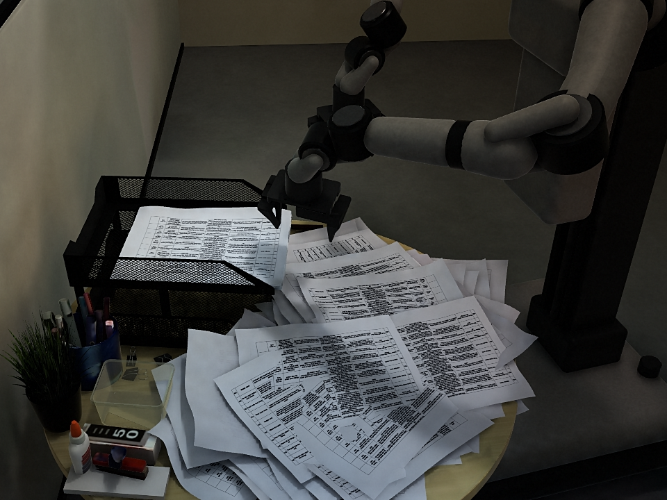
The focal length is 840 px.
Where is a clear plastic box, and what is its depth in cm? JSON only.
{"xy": [116, 404], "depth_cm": 125.0}
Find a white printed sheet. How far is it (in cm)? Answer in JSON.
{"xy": [282, 405], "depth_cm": 127.6}
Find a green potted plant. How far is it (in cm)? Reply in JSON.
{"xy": [60, 382], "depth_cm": 123.7}
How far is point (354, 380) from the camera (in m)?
1.313
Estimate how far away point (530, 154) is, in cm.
101.3
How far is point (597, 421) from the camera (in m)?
1.573
